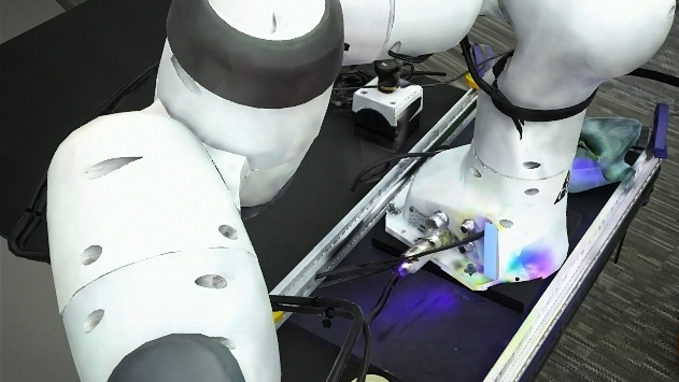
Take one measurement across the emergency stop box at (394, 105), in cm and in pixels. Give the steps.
True size ≈ 9.9 cm
Edges: (357, 90), (419, 115)
Size in pixels = √((419 − 357)² + (115 − 90)²) = 67 px
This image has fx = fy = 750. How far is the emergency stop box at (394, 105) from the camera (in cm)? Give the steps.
Depth = focal length × true size ÷ size in pixels = 750 × 9.9 ÷ 67 = 110.8 cm
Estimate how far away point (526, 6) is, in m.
0.632
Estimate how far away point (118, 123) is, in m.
0.415
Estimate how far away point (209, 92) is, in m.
0.427
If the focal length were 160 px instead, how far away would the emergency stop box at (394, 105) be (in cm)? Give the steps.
Depth = focal length × true size ÷ size in pixels = 160 × 9.9 ÷ 67 = 23.6 cm
